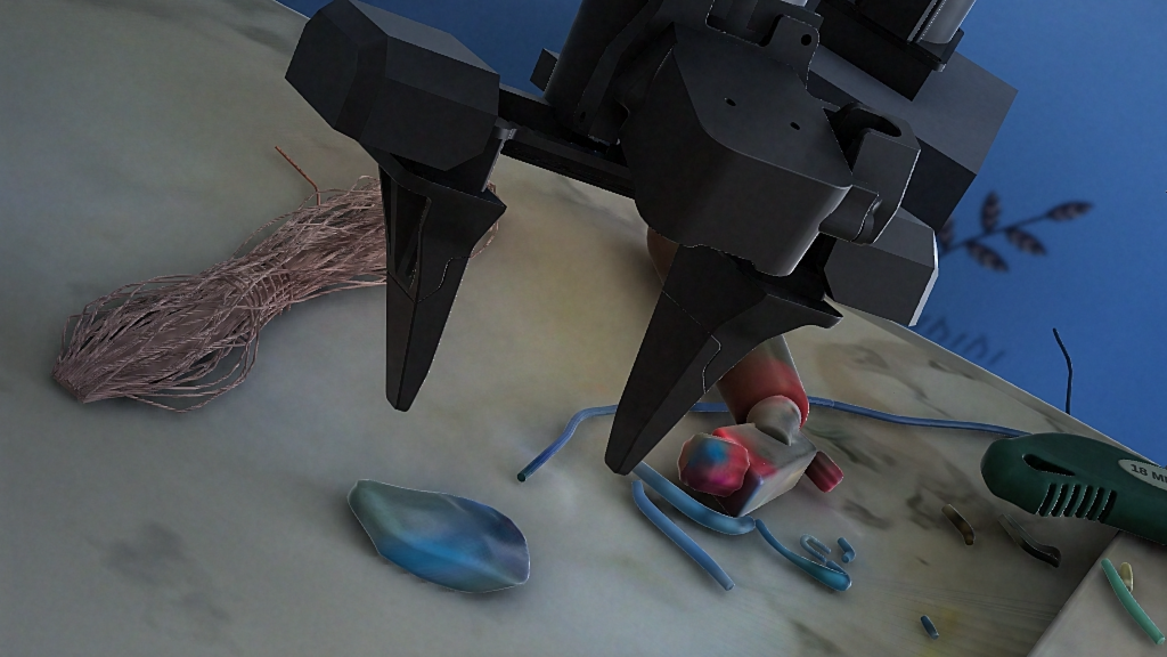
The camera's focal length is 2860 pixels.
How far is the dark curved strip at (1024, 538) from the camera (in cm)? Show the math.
Actual size ≈ 2.7 cm
Endpoints: (997, 519), (1060, 563)
Apparent size = sqrt((1060 - 997)^2 + (563 - 519)^2) = 77 px
Depth = focal length * actual size / apparent size = 2860 * 2.7 / 77 = 100.3 cm
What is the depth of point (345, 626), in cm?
77.9
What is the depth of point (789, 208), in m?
0.728
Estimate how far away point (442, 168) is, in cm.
74.7
